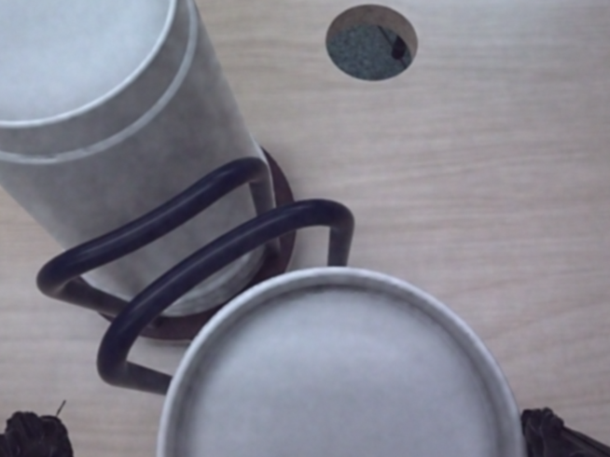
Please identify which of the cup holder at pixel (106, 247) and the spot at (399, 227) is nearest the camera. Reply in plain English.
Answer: The cup holder at pixel (106, 247), it seems.
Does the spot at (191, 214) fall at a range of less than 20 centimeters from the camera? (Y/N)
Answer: Y.
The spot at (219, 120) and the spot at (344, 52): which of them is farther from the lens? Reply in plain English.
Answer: The farther one is the spot at (344, 52).
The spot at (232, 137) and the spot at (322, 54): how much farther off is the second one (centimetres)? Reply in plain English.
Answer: Around 13.4 centimeters, I think.
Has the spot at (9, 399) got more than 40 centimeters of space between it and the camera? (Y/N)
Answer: N.
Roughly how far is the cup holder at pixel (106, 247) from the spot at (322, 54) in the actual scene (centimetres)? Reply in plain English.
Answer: I get 20.6 centimeters.
